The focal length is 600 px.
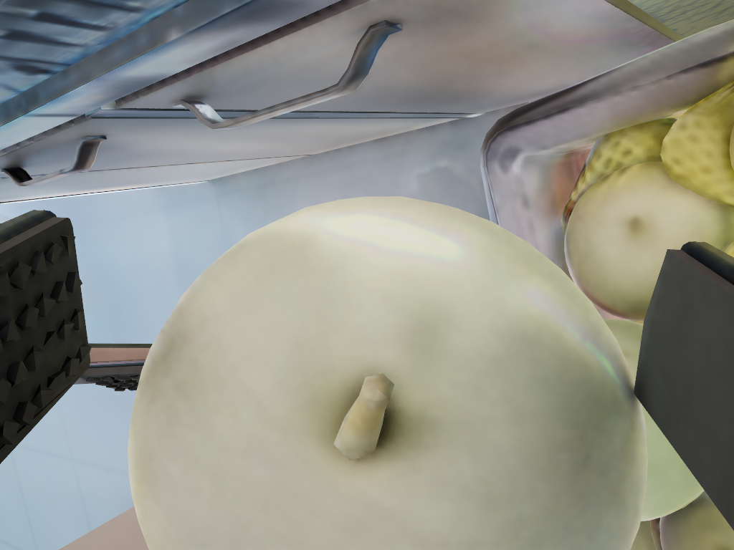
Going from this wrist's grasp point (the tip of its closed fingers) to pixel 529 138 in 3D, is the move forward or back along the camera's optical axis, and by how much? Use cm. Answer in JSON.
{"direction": "forward", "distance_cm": 24.3}

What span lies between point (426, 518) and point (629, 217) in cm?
28.3

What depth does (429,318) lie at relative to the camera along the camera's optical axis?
78 mm

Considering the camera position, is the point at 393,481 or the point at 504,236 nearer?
the point at 393,481

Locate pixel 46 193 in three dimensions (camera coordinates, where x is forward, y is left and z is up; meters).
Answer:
(1.158, 0.622, 0.158)

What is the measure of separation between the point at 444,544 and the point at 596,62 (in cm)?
77.1

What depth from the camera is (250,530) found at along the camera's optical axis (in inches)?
3.02

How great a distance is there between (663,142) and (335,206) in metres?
0.260

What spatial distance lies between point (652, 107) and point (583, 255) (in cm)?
8.6

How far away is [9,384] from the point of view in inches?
2.86

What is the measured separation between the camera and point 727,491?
0.069 metres

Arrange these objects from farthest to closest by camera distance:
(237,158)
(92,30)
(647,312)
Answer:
1. (237,158)
2. (92,30)
3. (647,312)

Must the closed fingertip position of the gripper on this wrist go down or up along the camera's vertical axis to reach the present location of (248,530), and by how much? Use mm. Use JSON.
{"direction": "down", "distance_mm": 28}

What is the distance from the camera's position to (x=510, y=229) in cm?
35.2

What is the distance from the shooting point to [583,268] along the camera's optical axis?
0.344 metres

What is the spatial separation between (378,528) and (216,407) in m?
0.026

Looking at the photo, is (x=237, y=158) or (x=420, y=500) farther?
(x=237, y=158)

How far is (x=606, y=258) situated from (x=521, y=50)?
0.324 meters

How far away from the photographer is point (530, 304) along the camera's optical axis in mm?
83

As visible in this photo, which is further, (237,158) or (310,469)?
(237,158)

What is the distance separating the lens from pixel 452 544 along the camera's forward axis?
2.86 inches

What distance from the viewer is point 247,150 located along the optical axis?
1.027 m

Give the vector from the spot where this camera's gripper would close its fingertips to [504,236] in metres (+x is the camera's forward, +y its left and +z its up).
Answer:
(0.006, -0.023, 0.011)

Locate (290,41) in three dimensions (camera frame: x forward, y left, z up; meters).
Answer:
(0.405, 0.052, 0.158)

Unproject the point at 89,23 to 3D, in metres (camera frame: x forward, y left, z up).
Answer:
(0.363, 0.169, 0.153)

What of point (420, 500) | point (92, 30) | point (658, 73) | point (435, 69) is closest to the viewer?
point (420, 500)

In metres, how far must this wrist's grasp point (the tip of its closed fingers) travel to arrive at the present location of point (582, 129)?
0.268
